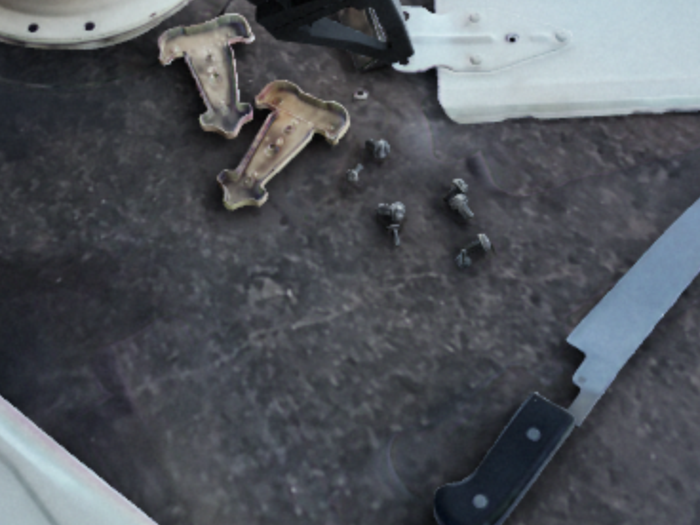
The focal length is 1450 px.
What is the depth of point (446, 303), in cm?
78.3
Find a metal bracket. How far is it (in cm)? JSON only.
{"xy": [191, 44], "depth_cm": 90.1}
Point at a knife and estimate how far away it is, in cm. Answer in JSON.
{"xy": [651, 280], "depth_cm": 77.9}
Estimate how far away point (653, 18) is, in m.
0.892
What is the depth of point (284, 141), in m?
0.849
